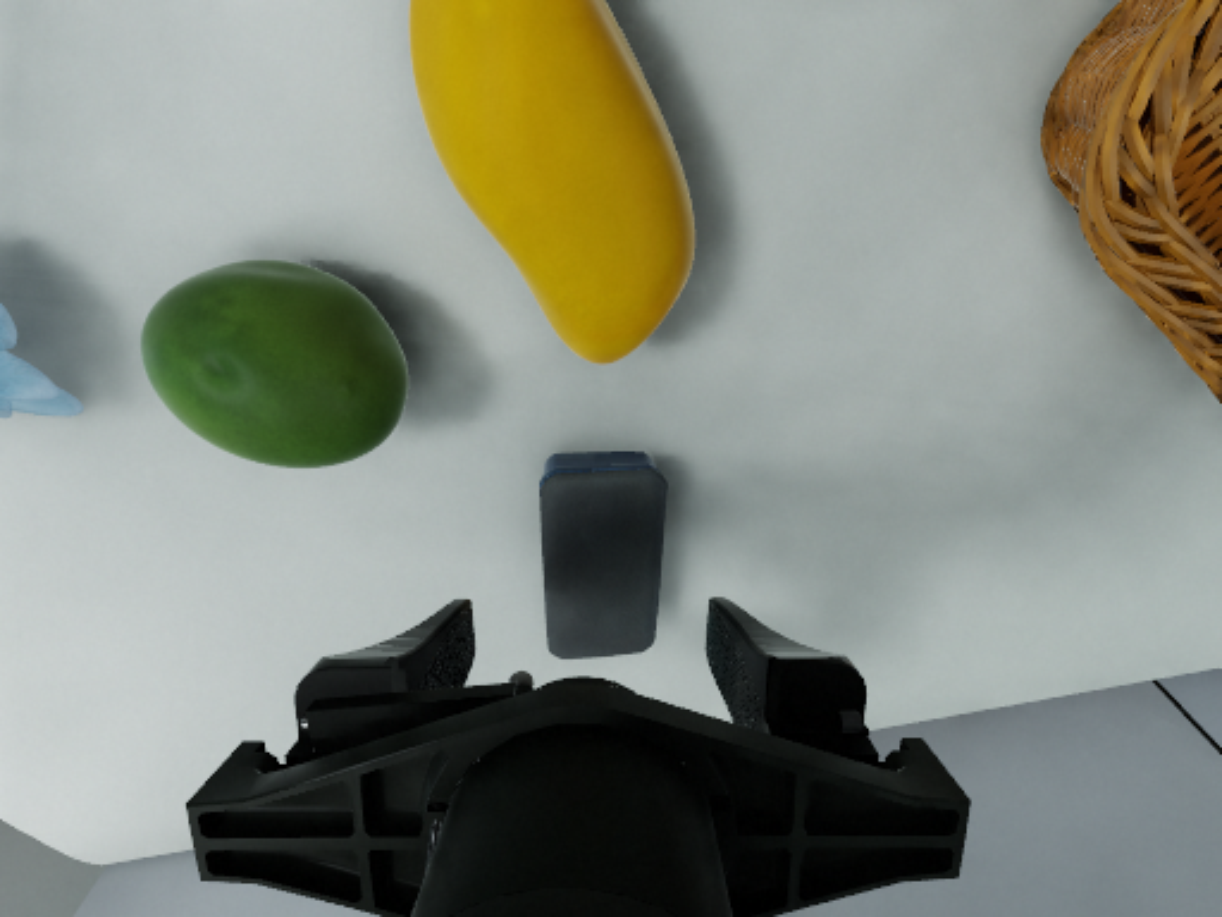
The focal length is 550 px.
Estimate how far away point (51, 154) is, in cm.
18.8
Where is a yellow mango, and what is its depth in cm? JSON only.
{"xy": [557, 91], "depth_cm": 13.3}
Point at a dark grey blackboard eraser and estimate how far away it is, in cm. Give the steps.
Position in the image: (602, 493)
Edges: (542, 555), (662, 555)
Size in pixels = 662 - 542 = 120 px
Physical size ≈ 5.4 cm
Distance = focal length · physical size / size in pixels = 550 · 5.4 / 120 = 24.8 cm
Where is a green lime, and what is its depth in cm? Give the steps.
Position in the image: (311, 333)
Edges: (274, 260), (274, 465)
Size in pixels = 465 - 260 = 205 px
Physical size ≈ 6.9 cm
Distance = focal length · physical size / size in pixels = 550 · 6.9 / 205 = 18.5 cm
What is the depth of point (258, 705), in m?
0.351
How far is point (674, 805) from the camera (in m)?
0.100
